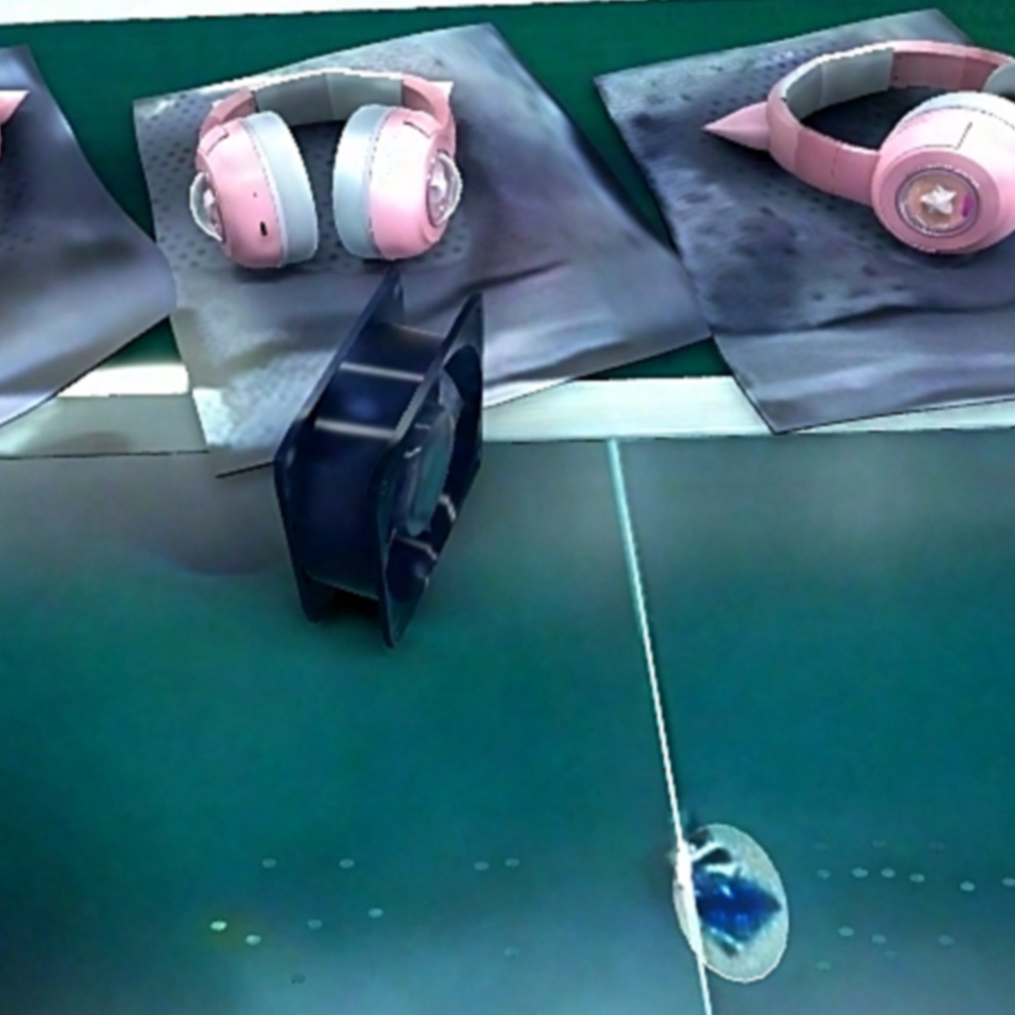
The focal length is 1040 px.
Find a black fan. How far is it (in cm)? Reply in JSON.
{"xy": [406, 476], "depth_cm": 44.2}
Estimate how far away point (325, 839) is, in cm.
43.0
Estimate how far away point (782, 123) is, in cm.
65.8
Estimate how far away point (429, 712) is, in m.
0.46
